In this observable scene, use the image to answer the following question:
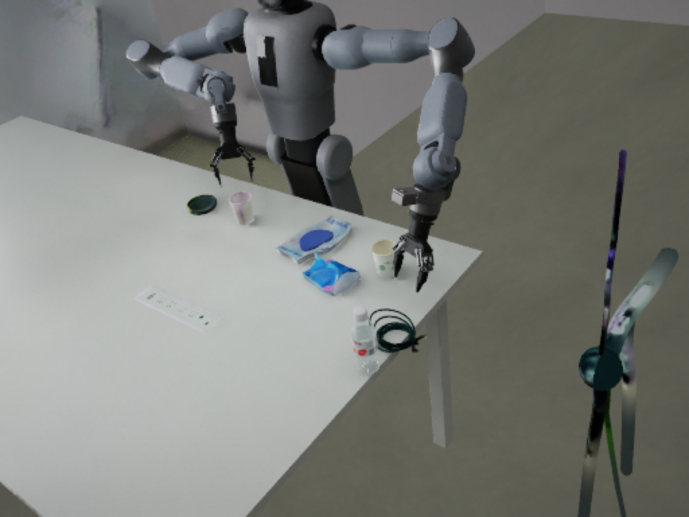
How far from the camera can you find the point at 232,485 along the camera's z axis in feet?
4.63

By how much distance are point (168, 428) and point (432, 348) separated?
2.724ft

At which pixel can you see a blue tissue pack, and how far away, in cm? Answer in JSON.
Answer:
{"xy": [334, 278], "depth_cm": 186.3}

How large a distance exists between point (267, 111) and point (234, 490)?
47.17 inches

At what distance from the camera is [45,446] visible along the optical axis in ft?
5.12

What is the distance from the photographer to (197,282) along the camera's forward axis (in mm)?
1988

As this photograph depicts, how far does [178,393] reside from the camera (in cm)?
163.9

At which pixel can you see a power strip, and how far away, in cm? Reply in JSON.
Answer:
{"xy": [197, 322], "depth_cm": 183.8}

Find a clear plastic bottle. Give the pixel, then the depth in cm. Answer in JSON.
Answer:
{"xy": [368, 350], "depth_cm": 156.1}

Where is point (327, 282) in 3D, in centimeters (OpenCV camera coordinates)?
(-4.5, 6.3, 187.6)

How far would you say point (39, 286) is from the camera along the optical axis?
81.50 inches

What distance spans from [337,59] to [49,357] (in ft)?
3.61

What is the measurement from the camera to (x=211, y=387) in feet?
5.39

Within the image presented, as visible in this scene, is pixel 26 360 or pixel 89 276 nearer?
pixel 26 360

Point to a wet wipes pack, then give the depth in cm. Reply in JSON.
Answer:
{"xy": [329, 230], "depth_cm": 208.6}

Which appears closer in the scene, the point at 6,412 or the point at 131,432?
the point at 131,432

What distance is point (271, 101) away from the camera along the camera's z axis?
2.12 meters

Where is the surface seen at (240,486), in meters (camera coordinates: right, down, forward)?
(-0.211, 0.461, 1.407)

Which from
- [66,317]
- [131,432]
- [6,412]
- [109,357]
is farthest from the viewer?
[66,317]

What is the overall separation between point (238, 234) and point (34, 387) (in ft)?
2.41

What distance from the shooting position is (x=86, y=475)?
147.7cm

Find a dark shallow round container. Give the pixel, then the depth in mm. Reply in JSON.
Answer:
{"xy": [201, 202], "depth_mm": 2321}

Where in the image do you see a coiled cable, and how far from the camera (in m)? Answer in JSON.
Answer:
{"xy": [411, 330], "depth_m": 1.690}
